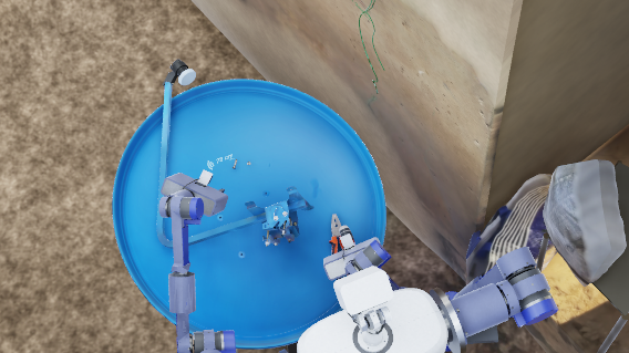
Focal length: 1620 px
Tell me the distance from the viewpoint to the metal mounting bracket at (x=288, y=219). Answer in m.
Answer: 4.12 meters
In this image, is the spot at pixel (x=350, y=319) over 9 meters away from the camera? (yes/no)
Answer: no
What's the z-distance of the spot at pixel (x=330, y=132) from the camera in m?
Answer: 4.38 meters
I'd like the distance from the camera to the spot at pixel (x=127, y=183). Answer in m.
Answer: 4.37 meters
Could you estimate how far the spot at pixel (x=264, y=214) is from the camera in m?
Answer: 4.18 meters
